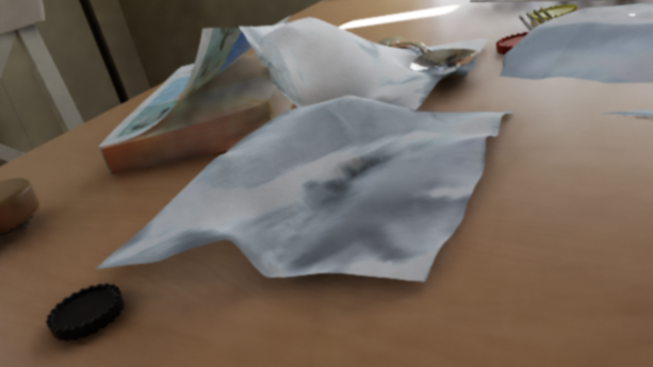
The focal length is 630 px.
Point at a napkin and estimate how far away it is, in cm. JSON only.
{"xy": [419, 192], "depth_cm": 28.0}
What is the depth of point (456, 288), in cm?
21.8
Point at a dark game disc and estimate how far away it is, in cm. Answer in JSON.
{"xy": [76, 319], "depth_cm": 26.4}
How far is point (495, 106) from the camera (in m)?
0.358
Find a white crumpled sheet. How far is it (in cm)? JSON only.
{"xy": [569, 51], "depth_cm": 38.4}
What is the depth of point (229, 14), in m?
1.251
